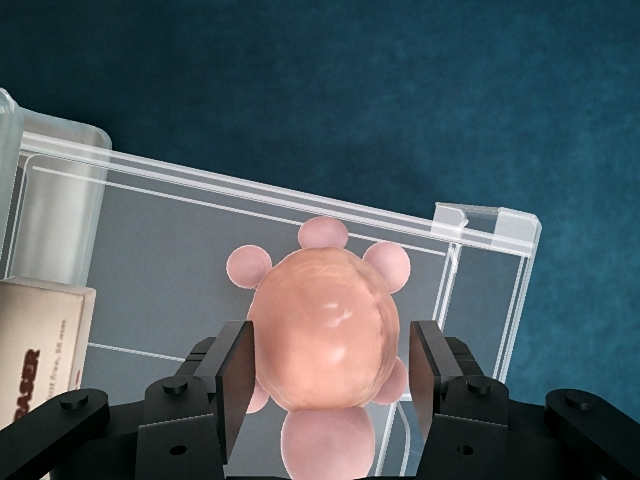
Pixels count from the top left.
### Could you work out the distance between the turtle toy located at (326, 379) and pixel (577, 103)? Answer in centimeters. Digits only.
13.4

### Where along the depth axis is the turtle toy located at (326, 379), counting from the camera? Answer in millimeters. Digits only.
152

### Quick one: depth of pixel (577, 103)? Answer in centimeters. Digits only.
19.0

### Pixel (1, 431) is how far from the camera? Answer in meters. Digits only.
0.097

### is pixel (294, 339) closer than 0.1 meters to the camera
No

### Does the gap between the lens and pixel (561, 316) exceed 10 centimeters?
Yes

